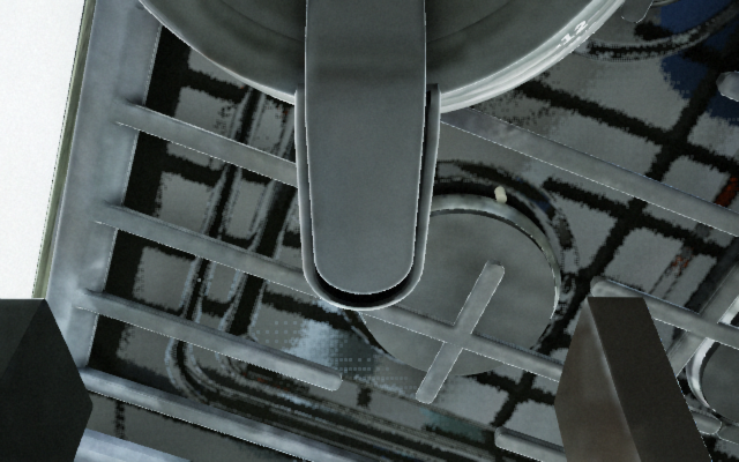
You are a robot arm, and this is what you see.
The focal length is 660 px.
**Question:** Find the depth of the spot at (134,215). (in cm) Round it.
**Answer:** Depth: 30 centimetres.

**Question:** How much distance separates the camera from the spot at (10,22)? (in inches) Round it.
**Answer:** It's about 12 inches away.

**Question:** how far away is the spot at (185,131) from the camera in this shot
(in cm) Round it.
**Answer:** It's about 28 centimetres away.

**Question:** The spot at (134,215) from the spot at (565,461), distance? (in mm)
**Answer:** It's about 253 millimetres.

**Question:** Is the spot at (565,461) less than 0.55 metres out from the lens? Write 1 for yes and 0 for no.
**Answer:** 1

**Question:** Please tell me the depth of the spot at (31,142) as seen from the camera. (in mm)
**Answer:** That's 326 millimetres.

